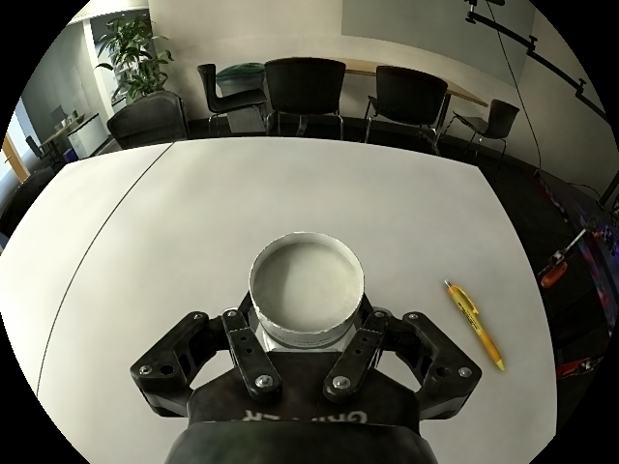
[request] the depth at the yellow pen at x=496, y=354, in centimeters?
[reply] 15.3 cm
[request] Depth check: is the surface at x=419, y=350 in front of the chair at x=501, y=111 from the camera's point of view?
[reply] Yes
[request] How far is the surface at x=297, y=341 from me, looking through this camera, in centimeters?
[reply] 10.3 cm
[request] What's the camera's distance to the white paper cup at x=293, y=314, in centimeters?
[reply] 10.9 cm
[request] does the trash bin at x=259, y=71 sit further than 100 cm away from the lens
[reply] Yes
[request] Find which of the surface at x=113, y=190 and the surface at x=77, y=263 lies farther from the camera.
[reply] The surface at x=113, y=190
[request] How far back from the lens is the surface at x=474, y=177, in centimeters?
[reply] 37.4 cm
